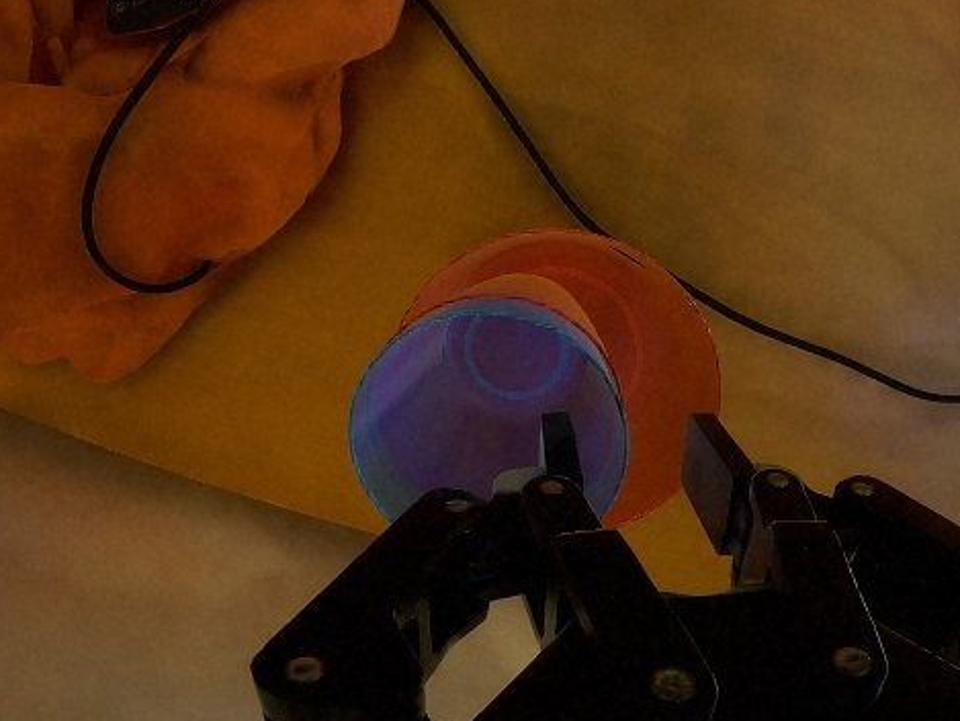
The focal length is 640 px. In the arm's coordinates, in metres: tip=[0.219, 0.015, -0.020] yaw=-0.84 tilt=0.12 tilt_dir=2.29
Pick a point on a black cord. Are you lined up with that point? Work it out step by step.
Black cord: at (699, 293)
Spot straight below the gripper: (621, 426)
Gap right in the picture: about 0.032 m
Gap up in the picture: about 0.025 m
Picture right, in the arm's axes = (cos(yaw), sin(yaw)) = (cos(-0.84), sin(-0.84)) = (0.667, -0.745)
Picture up, in the arm's axes = (-sin(yaw), cos(yaw)) = (0.745, 0.667)
Move = gap right * picture right + gap up * picture up = 0.032 * (0.667, -0.745) + 0.025 * (0.745, 0.667) = (0.040, -0.007) m
Goal = tip + move = (0.219, 0.015) + (0.040, -0.007) = (0.259, 0.008) m
Length of the move = sqrt(0.040^2 + (-0.007)^2) = 0.041 m
Lined up (within 0.02 m)? 0.041 >= 0.02, so no
